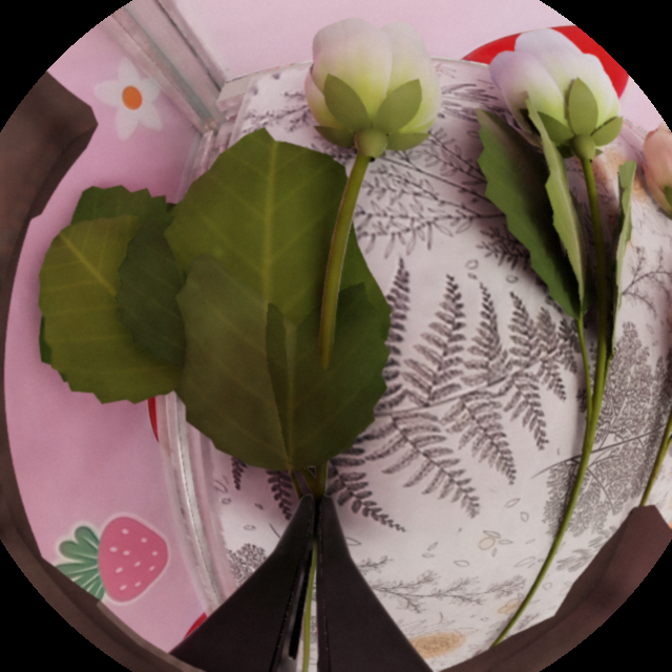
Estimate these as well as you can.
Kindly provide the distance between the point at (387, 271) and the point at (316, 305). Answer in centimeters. 2.8 centimetres
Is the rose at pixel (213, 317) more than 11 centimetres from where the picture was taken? No
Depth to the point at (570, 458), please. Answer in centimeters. 7.5 centimetres
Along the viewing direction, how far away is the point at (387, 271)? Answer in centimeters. 9.2 centimetres
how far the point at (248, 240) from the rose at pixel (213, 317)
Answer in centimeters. 3.0 centimetres
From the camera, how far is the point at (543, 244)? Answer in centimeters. 6.2 centimetres
